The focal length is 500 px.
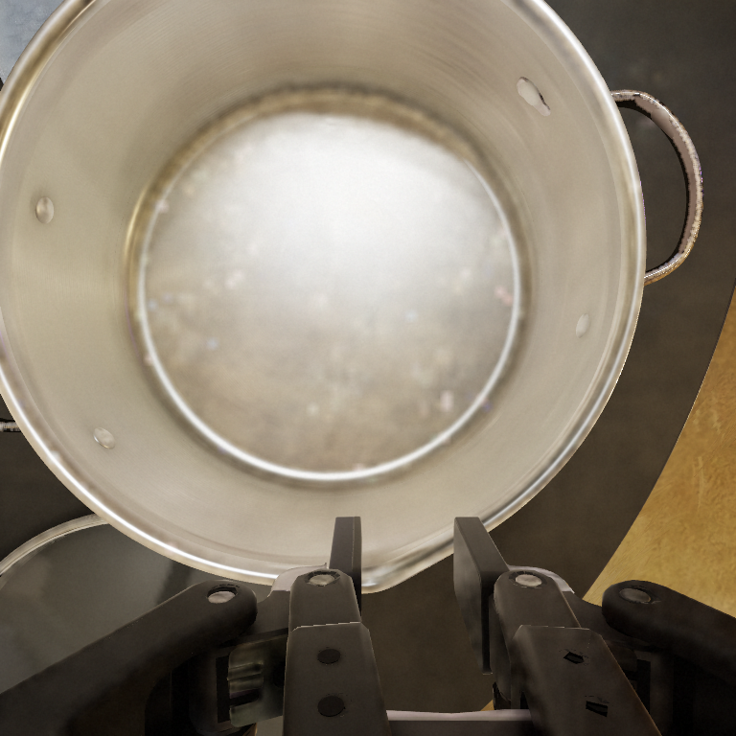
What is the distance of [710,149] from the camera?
0.291m

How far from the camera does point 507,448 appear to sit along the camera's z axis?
23.0 centimetres

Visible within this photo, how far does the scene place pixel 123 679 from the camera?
0.224 feet

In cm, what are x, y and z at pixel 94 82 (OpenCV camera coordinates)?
(-11.6, -12.1, 21.2)

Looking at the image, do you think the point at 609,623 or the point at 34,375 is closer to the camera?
the point at 609,623

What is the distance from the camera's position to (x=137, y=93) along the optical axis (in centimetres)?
23.5

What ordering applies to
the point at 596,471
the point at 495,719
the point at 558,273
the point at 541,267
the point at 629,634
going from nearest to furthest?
the point at 495,719 → the point at 629,634 → the point at 558,273 → the point at 541,267 → the point at 596,471

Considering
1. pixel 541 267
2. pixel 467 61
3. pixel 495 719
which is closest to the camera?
pixel 495 719

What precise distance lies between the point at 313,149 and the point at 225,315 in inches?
4.28

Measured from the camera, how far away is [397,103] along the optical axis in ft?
0.934

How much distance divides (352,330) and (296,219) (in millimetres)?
71

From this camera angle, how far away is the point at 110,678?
6.8 cm

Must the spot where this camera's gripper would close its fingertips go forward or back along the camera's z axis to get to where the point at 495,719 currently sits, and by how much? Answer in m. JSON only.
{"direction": "back", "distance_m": 0.077}

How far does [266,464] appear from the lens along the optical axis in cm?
29.6

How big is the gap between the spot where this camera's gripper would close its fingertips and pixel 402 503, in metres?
0.109

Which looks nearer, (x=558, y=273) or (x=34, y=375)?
(x=34, y=375)

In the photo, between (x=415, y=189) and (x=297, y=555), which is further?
(x=415, y=189)

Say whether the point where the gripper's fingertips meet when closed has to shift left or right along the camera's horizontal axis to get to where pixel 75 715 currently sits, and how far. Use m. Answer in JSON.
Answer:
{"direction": "left", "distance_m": 0.047}

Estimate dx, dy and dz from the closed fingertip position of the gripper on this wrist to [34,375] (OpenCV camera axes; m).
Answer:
(-0.146, -0.048, 0.062)

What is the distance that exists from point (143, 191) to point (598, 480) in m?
0.315

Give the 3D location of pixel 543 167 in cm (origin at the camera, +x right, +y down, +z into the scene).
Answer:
(8.5, -9.7, 24.1)

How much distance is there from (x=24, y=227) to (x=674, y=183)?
33.6 centimetres

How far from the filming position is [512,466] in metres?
0.211

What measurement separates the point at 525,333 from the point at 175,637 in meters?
0.249

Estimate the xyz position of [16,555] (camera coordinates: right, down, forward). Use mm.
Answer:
(-203, 108, 289)

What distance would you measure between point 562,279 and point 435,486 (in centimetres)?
12.1

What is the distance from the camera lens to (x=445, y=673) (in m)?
0.306
